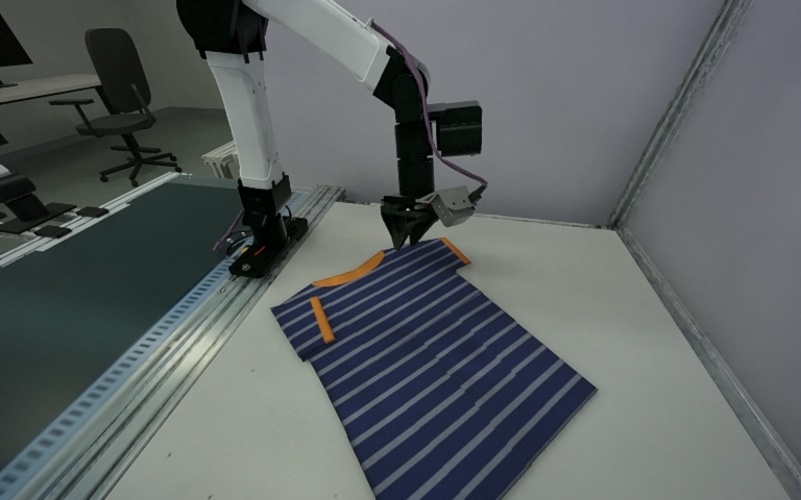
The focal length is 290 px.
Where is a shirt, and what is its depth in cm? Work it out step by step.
Location: (384, 364)
Edges: (379, 251), (511, 488)
Size in the image = √((511 - 379)² + (488 - 251)²) = 271 px
Physical size ≈ 41.3 cm
Distance from the camera = focal length · physical size / size in the image = 290 · 41.3 / 271 = 44.2 cm
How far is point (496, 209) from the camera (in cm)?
80.0
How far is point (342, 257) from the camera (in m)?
0.605
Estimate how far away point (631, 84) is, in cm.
57.6
